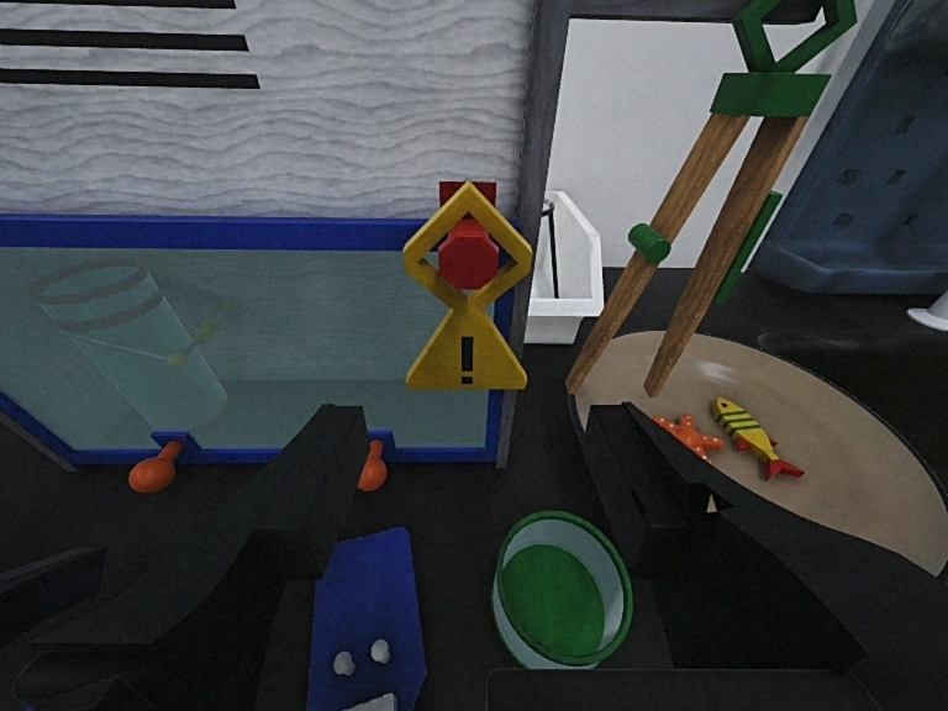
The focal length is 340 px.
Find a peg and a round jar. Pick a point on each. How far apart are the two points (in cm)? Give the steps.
Peg: at (473, 259), depth ≈ 10.7 cm
Round jar: at (541, 574), depth ≈ 20.4 cm
Offset across the image ≈ 16.7 cm
Depth offset = 20.4 - 10.7 = 9.7 cm
Straight-line distance = √(offset across the image² + depth offset²) = √(16.7² + 9.7²) = 19.3 cm
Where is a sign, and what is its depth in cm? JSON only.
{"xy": [470, 337], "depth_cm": 15.2}
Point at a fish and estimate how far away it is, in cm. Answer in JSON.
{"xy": [735, 417], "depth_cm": 26.1}
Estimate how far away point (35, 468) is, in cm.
25.7
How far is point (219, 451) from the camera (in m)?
0.245
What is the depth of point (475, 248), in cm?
10.4
